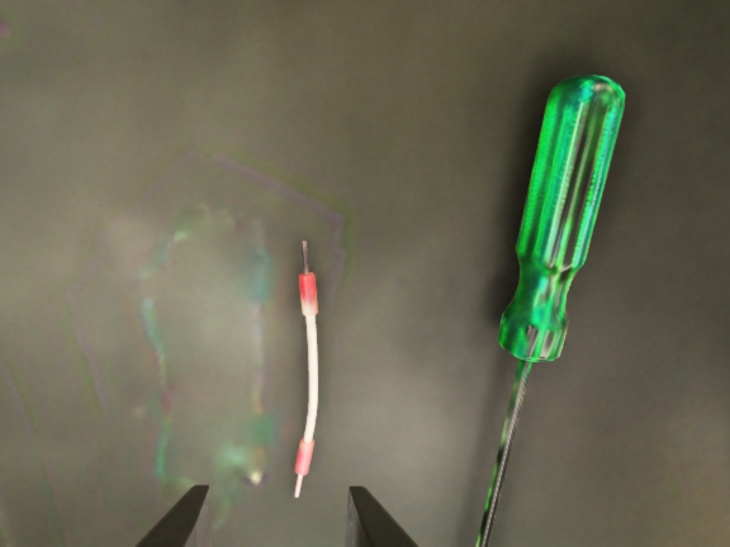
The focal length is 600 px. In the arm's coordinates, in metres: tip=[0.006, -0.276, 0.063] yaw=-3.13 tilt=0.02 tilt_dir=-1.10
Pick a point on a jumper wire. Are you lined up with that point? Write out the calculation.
Jumper wire: at (306, 296)
Going straight down, the gripper lands at: (283, 367)
Gap right in the image ≈ 0.005 m
Gap up in the image ≈ 0.023 m
Image right, in the arm's axes = (cos(yaw), sin(yaw)) = (cos(-3.13), sin(-3.13)) = (-1.000, -0.012)
Image up, in the arm's axes = (-sin(yaw), cos(yaw)) = (0.012, -1.000)
Move = gap right · image right + gap up · image up = 0.005 · (-1.000, -0.012) + 0.023 · (0.012, -1.000) = (-0.005, -0.023) m
New position = tip + move = (0.006, -0.276) + (-0.005, -0.023) = (0.001, -0.299) m
Length of the move = √((-0.005)² + (-0.023)²) = 0.024 m
Lined up (within 0.02 m)? 0.024 ≥ 0.02, so no
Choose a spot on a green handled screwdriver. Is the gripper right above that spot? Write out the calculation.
Green handled screwdriver: at (535, 314)
Going straight down, the gripper lands at: (283, 367)
Gap right in the image ≈ 0.059 m
Gap up in the image ≈ 0.023 m
Image right, in the arm's axes = (cos(yaw), sin(yaw)) = (cos(-3.13), sin(-3.13)) = (-1.000, -0.012)
Image up, in the arm's axes = (-sin(yaw), cos(yaw)) = (0.012, -1.000)
Move = gap right · image right + gap up · image up = 0.059 · (-1.000, -0.012) + 0.023 · (0.012, -1.000) = (-0.059, -0.024) m
New position = tip + move = (0.006, -0.276) + (-0.059, -0.024) = (-0.053, -0.300) m
Length of the move = √((-0.059)² + (-0.024)²) = 0.064 m
Lined up (within 0.02 m)? 0.064 ≥ 0.02, so no
